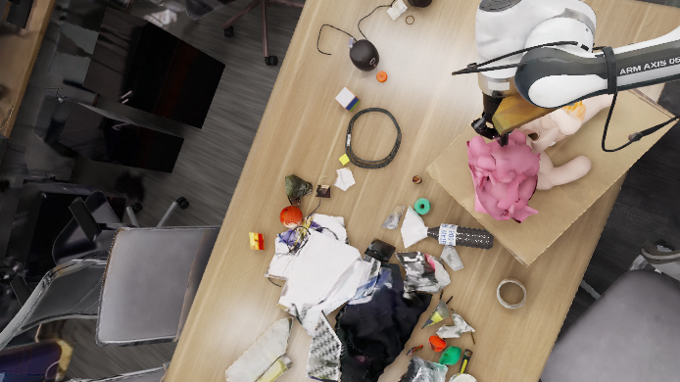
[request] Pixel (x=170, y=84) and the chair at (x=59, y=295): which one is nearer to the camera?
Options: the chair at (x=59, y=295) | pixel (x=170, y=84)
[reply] the chair at (x=59, y=295)
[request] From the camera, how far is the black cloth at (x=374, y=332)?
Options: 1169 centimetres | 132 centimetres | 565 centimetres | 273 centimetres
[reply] 132 centimetres
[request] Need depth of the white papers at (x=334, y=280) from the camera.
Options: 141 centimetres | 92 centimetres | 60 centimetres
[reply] 141 centimetres
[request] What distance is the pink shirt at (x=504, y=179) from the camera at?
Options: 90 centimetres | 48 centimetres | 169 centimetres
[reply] 90 centimetres
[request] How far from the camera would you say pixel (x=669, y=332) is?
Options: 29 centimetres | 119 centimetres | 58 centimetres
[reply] 119 centimetres
